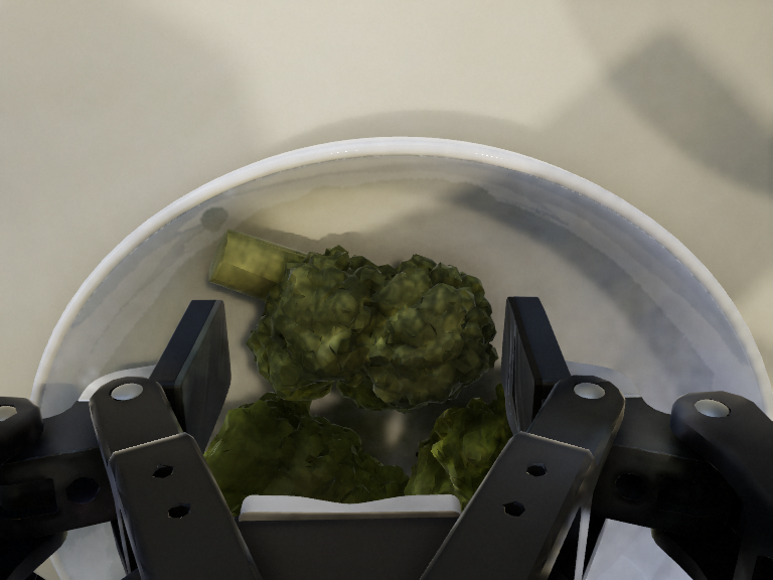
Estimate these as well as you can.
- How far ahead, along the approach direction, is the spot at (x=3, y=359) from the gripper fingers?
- 0.046 meters or so.
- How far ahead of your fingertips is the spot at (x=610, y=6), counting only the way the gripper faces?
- 0.044 meters forward.
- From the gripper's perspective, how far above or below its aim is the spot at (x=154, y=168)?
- 0.025 meters up in the wrist view.
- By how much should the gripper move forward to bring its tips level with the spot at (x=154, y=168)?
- 0.045 meters forward.
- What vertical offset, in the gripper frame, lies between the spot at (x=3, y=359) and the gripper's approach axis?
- Approximately 0.034 meters down.
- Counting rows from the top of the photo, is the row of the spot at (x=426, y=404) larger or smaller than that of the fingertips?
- The row number is larger for the spot at (x=426, y=404).
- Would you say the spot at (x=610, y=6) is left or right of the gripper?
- Should be right.
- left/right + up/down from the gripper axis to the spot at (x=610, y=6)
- It's 0.060 meters right and 0.067 meters up in the gripper's frame.
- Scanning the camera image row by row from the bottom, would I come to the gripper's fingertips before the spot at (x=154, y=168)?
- Yes.
